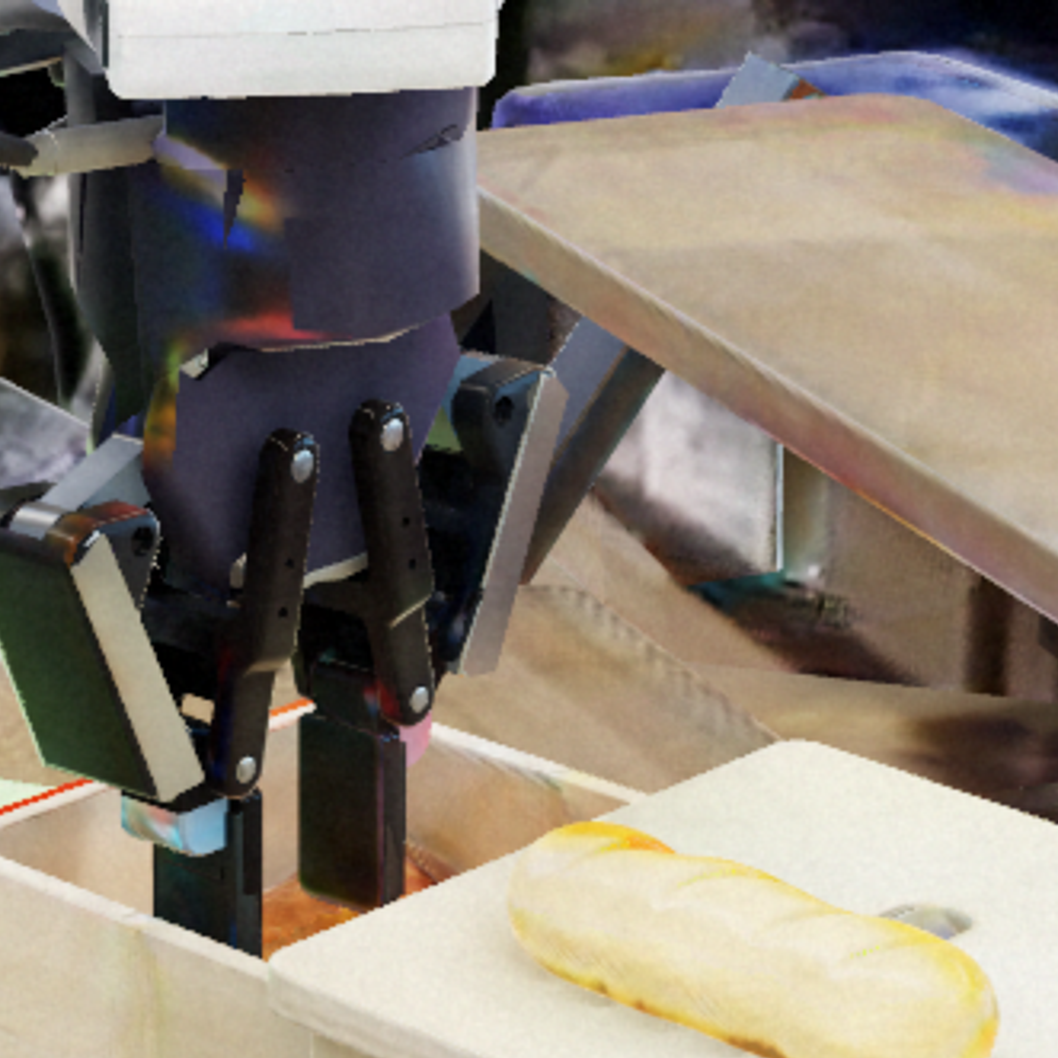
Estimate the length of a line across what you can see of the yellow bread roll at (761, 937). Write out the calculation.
Actual span ≈ 3.0 cm
Edges: (723, 1041), (782, 881)
Span in the image = √((782 - 723)² + (1041 - 881)²) = 171 px
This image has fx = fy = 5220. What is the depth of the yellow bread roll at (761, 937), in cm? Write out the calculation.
Depth = focal length × actual span / span in the image = 5220 × 3.0 / 171 = 91.6 cm
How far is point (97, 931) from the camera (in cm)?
98.1
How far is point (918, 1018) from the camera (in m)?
0.85
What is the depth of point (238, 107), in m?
0.90
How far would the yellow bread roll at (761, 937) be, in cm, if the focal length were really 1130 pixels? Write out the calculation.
Depth = focal length × actual span / span in the image = 1130 × 3.0 / 171 = 19.8 cm
